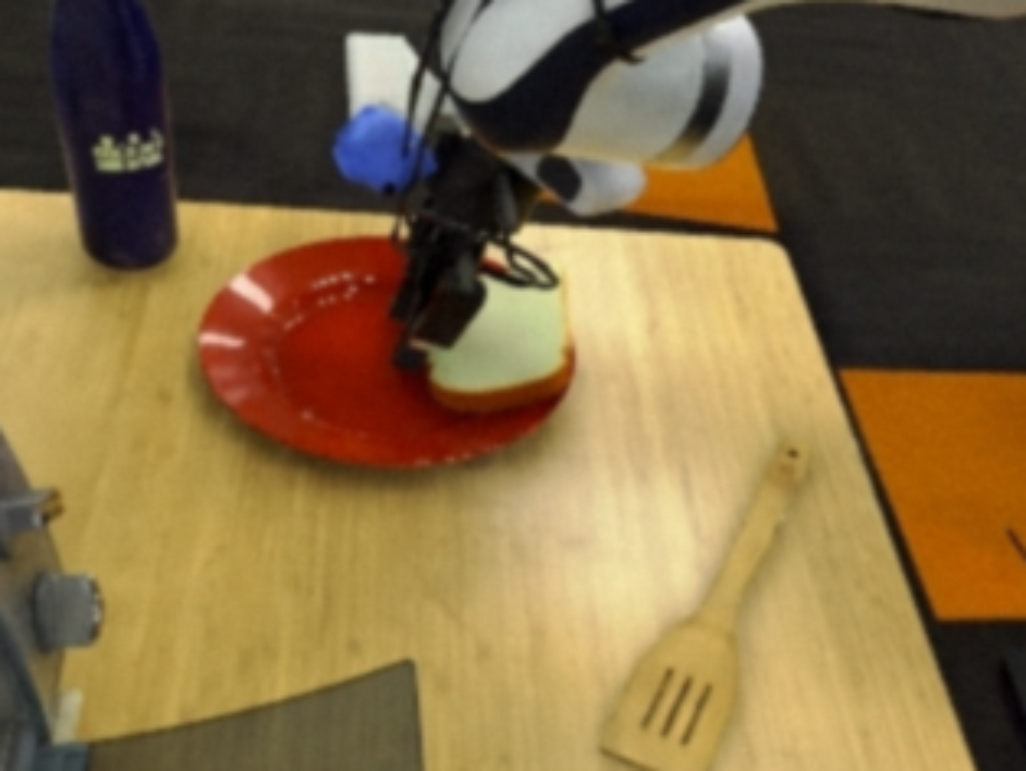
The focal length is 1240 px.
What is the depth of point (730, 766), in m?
0.676
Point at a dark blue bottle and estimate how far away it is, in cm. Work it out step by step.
Pixel: (112, 164)
Endpoints: (55, 112), (166, 96)
Apparent size = √((166 − 55)² + (112 − 96)²) = 112 px
Actual size ≈ 7.2 cm
Distance from the camera = focal length × actual size ÷ apparent size = 1240 × 7.2 ÷ 112 = 79.7 cm
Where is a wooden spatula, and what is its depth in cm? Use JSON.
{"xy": [694, 641], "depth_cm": 72.3}
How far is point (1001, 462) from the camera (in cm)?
220.4
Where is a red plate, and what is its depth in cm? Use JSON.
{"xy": [285, 311], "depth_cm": 89.3}
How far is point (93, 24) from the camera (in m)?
0.790
